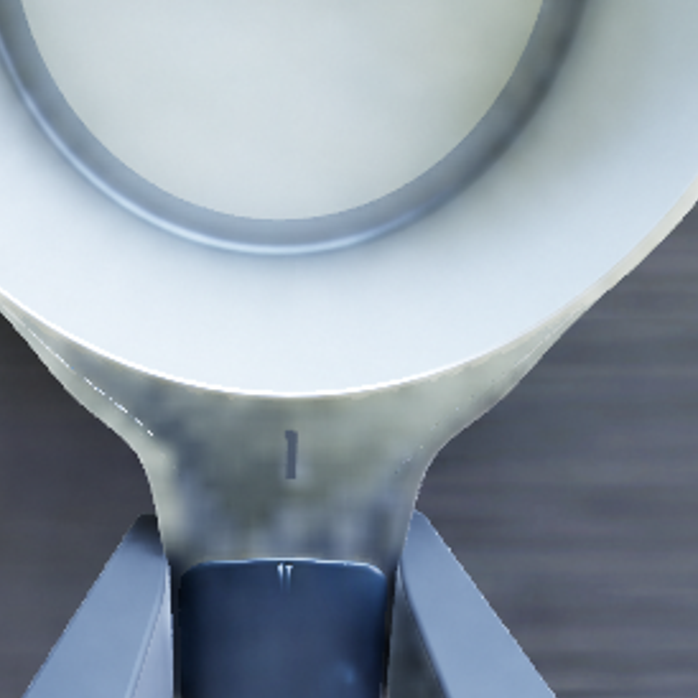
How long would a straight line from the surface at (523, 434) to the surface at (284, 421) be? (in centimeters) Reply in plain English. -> The Euclidean distance from the surface at (523, 434) to the surface at (284, 421) measures 8.2 cm.
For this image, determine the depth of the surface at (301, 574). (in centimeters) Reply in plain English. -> From the viewpoint of this photo, the surface at (301, 574) is 10.0 cm away.
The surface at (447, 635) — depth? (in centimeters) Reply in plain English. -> The surface at (447, 635) lies at roughly 9.3 cm from the camera.
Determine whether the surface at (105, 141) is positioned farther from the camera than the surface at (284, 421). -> Yes
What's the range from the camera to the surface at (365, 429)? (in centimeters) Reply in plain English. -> The surface at (365, 429) is at a depth of 9.6 cm.
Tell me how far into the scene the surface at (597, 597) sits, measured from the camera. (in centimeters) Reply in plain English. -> Measured from the camera, the surface at (597, 597) is 18.1 cm away.
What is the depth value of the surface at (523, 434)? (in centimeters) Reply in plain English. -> From the viewpoint of this photo, the surface at (523, 434) is 16.8 cm away.
